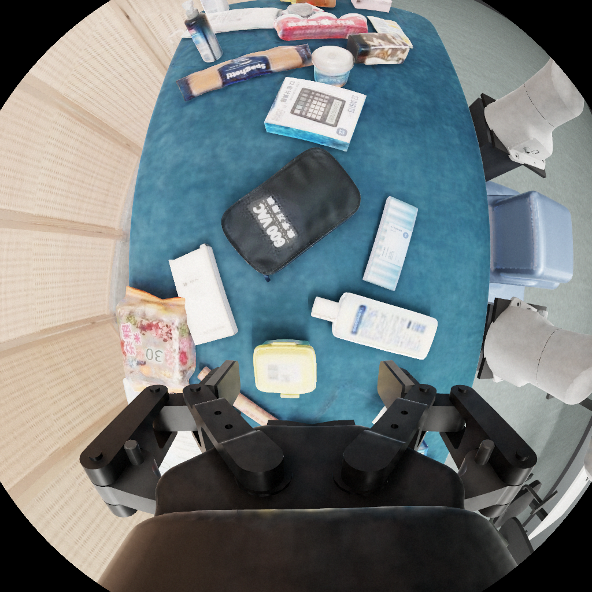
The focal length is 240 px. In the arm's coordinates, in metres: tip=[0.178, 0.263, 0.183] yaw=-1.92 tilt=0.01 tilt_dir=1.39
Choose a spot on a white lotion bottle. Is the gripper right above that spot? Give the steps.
White lotion bottle: pixel (359, 310)
Where the gripper would land: (308, 309)
Error right in the image ≈ 0.076 m
Error up in the image ≈ 0.004 m
Image right, in the arm's axes = (cos(yaw), sin(yaw)) = (cos(-1.92), sin(-1.92)) = (-0.342, -0.940)
Image up, in the arm's axes = (-sin(yaw), cos(yaw)) = (0.940, -0.342)
Move = error right × image right + error up × image up = 0.076 × (-0.342, -0.940) + 0.004 × (0.940, -0.342) = (-0.022, -0.073) m
New position = tip + move = (0.178, 0.263) + (-0.022, -0.073) = (0.156, 0.190) m
Distance to move = √((-0.022)² + (-0.073)²) = 0.076 m
Lined up (within 0.02 m)? 0.076 ≥ 0.02, so no
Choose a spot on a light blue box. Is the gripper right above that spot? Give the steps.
Light blue box: pixel (395, 241)
Where the gripper would land: (308, 309)
Error right in the image ≈ 0.138 m
Error up in the image ≈ 0.111 m
Image right, in the arm's axes = (cos(yaw), sin(yaw)) = (cos(-1.92), sin(-1.92)) = (-0.342, -0.940)
Image up, in the arm's axes = (-sin(yaw), cos(yaw)) = (0.940, -0.342)
Move = error right × image right + error up × image up = 0.138 × (-0.342, -0.940) + 0.111 × (0.940, -0.342) = (0.057, -0.168) m
New position = tip + move = (0.178, 0.263) + (0.057, -0.168) = (0.235, 0.095) m
Distance to move = √(0.057² + (-0.168)²) = 0.177 m
Lined up (within 0.02 m)? 0.177 ≥ 0.02, so no
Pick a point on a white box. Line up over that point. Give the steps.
White box: pixel (201, 298)
Where the gripper would land: (308, 309)
Error right in the image ≈ -0.171 m
Error up in the image ≈ 0.022 m
Image right, in the arm's axes = (cos(yaw), sin(yaw)) = (cos(-1.92), sin(-1.92)) = (-0.342, -0.940)
Image up, in the arm's axes = (-sin(yaw), cos(yaw)) = (0.940, -0.342)
Move = error right × image right + error up × image up = -0.171 × (-0.342, -0.940) + 0.022 × (0.940, -0.342) = (0.079, 0.153) m
New position = tip + move = (0.178, 0.263) + (0.079, 0.153) = (0.257, 0.416) m
Distance to move = √(0.079² + 0.153²) = 0.172 m
Lined up before moving (within 0.02 m)? 0.172 ≥ 0.02, so no
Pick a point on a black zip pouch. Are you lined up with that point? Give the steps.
Black zip pouch: pixel (295, 189)
Where the gripper would land: (308, 309)
Error right in the image ≈ -0.016 m
Error up in the image ≈ 0.181 m
Image right, in the arm's axes = (cos(yaw), sin(yaw)) = (cos(-1.92), sin(-1.92)) = (-0.342, -0.940)
Image up, in the arm's axes = (-sin(yaw), cos(yaw)) = (0.940, -0.342)
Move = error right × image right + error up × image up = -0.016 × (-0.342, -0.940) + 0.181 × (0.940, -0.342) = (0.176, -0.047) m
New position = tip + move = (0.178, 0.263) + (0.176, -0.047) = (0.354, 0.216) m
Distance to move = √(0.176² + (-0.047)²) = 0.182 m
Lined up (within 0.02 m)? 0.182 ≥ 0.02, so no
